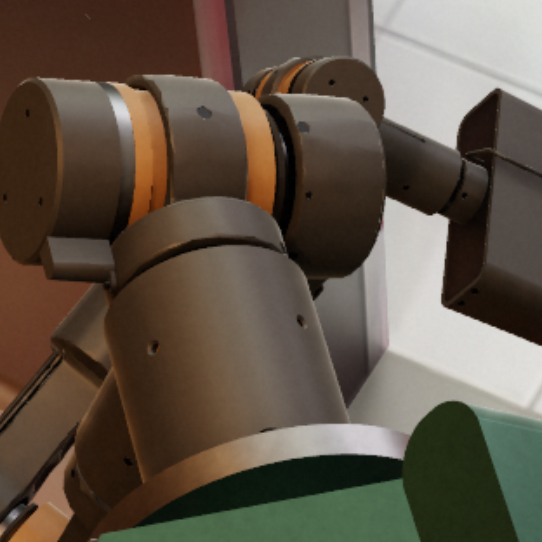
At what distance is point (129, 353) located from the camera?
1.459m

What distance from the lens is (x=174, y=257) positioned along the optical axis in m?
1.462

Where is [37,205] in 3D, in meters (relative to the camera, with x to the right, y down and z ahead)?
(-0.103, -0.029, 1.497)

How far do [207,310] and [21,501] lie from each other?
432 mm

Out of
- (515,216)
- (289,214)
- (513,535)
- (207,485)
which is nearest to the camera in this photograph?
(513,535)

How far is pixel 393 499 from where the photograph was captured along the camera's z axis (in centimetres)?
133.3

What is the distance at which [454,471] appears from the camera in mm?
1134

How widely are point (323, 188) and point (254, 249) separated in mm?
74

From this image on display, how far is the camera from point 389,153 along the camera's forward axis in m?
1.953

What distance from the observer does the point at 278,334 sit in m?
1.442

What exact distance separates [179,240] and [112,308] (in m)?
0.042

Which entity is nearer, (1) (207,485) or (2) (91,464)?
(1) (207,485)

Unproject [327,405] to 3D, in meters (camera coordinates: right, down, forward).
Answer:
(0.024, 0.057, 1.433)

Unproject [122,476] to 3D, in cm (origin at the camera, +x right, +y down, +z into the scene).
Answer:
(-7.4, 10.3, 169.2)

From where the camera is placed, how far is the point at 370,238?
60.99 inches

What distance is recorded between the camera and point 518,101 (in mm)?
2019

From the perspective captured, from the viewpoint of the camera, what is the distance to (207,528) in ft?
4.335

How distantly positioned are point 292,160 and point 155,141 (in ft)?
0.400

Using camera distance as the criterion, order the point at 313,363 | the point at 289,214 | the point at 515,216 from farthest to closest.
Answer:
the point at 515,216 > the point at 289,214 > the point at 313,363

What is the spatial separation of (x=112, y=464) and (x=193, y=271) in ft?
0.850

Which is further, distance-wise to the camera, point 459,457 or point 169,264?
point 169,264

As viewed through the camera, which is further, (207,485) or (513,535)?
(207,485)

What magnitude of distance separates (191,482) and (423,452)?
227 millimetres
